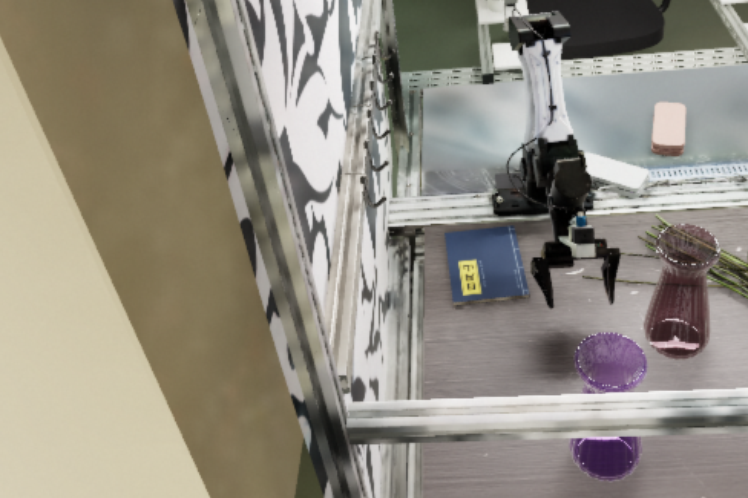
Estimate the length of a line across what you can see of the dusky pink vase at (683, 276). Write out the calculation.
Actual size: about 22.6 cm
Endpoints: (673, 360), (690, 225)
Size in the image = sqrt((690 - 673)^2 + (360 - 225)^2) = 136 px
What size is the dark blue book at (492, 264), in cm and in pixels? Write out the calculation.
Actual size: about 13.9 cm
Endpoints: (449, 269), (522, 261)
Size in the image = sqrt((522 - 449)^2 + (269 - 261)^2) = 73 px
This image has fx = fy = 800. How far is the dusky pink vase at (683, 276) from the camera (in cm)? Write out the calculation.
Distance = focal length * actual size / size in the image = 800 * 22.6 / 136 = 132.9 cm
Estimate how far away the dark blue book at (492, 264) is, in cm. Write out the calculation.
Distance = focal length * actual size / size in the image = 800 * 13.9 / 73 = 152.3 cm
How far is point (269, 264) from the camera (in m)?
0.652
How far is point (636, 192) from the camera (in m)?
1.620
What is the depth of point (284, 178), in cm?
62.4
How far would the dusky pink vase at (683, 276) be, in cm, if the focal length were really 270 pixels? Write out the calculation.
Distance = focal length * actual size / size in the image = 270 * 22.6 / 136 = 44.9 cm
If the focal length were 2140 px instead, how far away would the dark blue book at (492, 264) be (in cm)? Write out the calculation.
Distance = focal length * actual size / size in the image = 2140 * 13.9 / 73 = 407.5 cm
